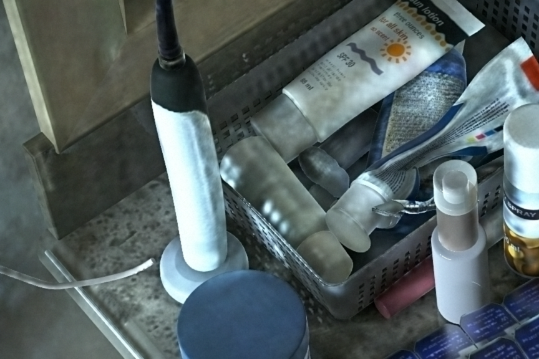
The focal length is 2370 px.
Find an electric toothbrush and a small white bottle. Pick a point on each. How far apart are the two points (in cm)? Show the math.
Electric toothbrush: at (203, 181), depth ≈ 128.0 cm
Small white bottle: at (469, 273), depth ≈ 128.9 cm
Gap across the image ≈ 15.3 cm
Depth gap = 128.9 - 128.0 = 0.9 cm
Distance = √(gap across the image² + depth gap²) = √(15.3² + 0.9²) = 15.3 cm
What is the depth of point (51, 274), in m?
1.429
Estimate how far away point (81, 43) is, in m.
1.278
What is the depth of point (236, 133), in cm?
139.4
